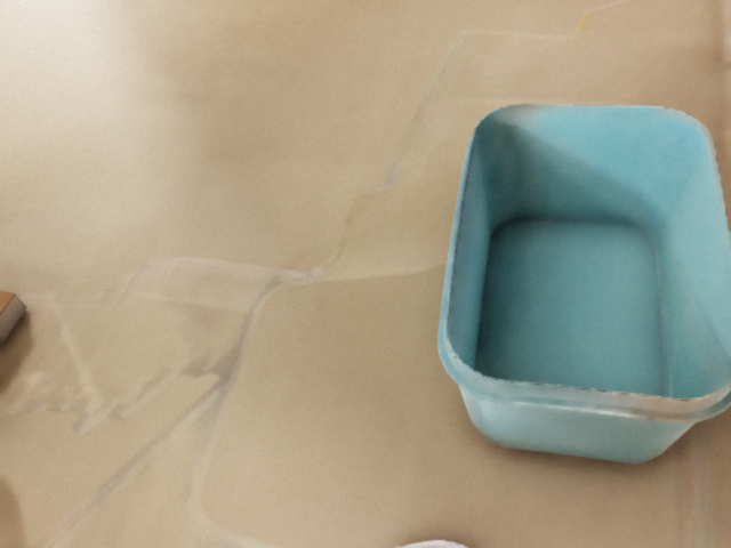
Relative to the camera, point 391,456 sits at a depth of 27.2cm.
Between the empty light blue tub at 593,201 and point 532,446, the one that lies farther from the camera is the empty light blue tub at 593,201.
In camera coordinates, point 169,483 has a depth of 27.7cm.
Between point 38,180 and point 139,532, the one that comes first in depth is point 139,532.
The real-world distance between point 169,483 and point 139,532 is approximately 2.1cm.
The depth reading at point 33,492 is 28.2cm.
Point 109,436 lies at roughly 29.3cm from the camera.
